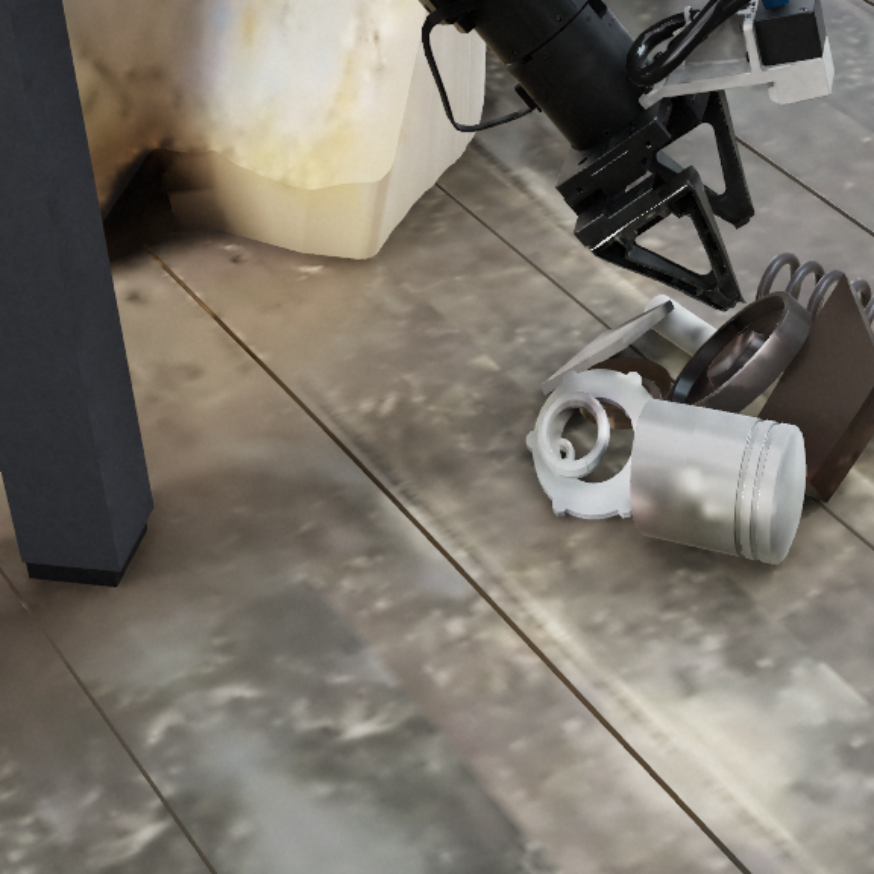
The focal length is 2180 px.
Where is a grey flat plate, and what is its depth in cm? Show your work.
Location: (595, 352)
Endpoints: (543, 383), (673, 305)
Span in the image = √((673 - 543)² + (383 - 305)²) = 152 px
Actual span ≈ 8.8 cm
Distance = focal length × actual span / span in the image = 2180 × 8.8 / 152 = 126.2 cm
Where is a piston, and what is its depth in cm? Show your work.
Location: (674, 487)
Endpoints: (631, 464), (804, 498)
Span in the image = √((804 - 631)² + (498 - 464)²) = 176 px
Actual span ≈ 8.6 cm
Distance = focal length × actual span / span in the image = 2180 × 8.6 / 176 = 106.5 cm
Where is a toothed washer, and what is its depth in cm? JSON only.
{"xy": [556, 413], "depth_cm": 115.1}
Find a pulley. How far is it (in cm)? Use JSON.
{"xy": [726, 378], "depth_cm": 114.3}
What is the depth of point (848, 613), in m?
1.047
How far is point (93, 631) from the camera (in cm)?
104.7
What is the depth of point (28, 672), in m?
1.025
